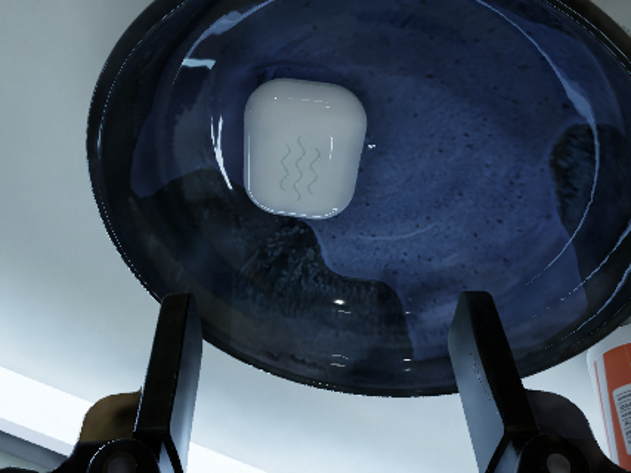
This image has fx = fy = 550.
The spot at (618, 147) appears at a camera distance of 17.3cm.
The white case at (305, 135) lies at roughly 19.8cm from the camera.
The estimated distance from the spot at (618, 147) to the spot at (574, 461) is 11.0cm.
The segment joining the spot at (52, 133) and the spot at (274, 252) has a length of 12.1cm.
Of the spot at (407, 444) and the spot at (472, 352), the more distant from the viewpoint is the spot at (407, 444).
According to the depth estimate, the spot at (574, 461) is 10.0cm from the camera.
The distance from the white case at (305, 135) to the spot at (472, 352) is 10.3cm.
